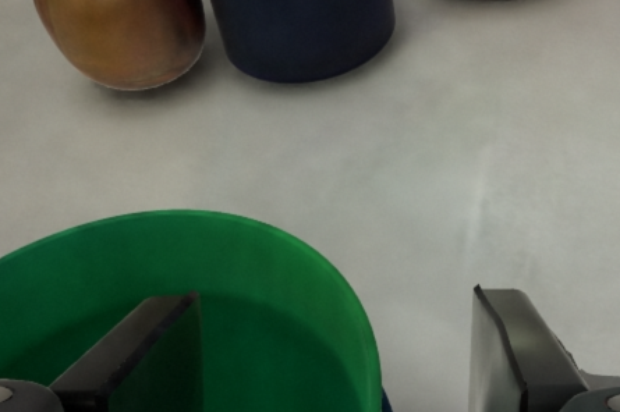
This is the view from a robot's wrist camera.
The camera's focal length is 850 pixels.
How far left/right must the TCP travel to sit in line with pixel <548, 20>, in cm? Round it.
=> Maybe 7 cm to the right.
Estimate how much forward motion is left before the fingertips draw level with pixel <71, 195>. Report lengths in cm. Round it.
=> About 20 cm, forward only.
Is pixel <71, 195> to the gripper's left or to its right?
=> left
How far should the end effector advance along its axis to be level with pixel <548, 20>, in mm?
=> About 253 mm along the axis.
